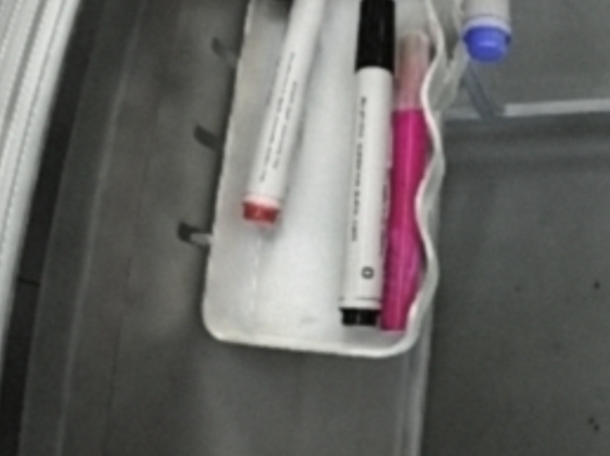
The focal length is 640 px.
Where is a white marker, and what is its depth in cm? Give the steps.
Location: (374, 166)
Endpoints: (358, 328), (374, 68)
Size in the image = √((374 - 358)² + (328 - 68)²) = 260 px
True size ≈ 10.5 cm
Depth = focal length · true size / size in the image = 640 · 10.5 / 260 = 25.8 cm
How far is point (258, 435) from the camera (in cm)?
27.5
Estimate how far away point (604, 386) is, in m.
0.738
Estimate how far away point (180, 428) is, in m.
0.225
